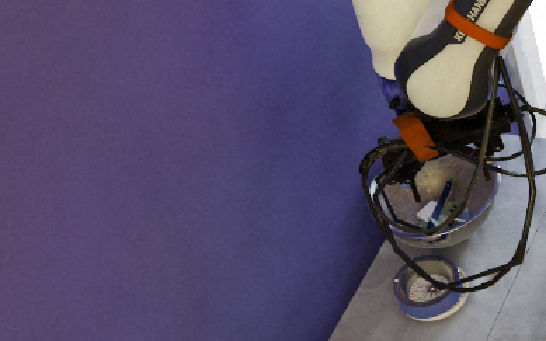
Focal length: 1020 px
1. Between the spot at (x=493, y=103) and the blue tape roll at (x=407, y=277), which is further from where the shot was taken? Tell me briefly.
the blue tape roll at (x=407, y=277)
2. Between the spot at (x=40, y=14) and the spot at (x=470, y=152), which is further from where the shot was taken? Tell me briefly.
the spot at (x=470, y=152)
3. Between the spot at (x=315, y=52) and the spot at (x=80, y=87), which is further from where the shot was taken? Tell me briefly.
the spot at (x=315, y=52)
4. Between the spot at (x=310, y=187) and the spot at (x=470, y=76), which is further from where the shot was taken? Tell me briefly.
the spot at (x=310, y=187)
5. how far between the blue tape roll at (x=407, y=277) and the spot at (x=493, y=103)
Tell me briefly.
It's about 509 mm.
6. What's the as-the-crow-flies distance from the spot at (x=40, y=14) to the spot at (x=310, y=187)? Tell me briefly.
Just about 538 mm.
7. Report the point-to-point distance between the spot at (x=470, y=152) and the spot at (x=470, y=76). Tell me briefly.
Just about 269 mm.
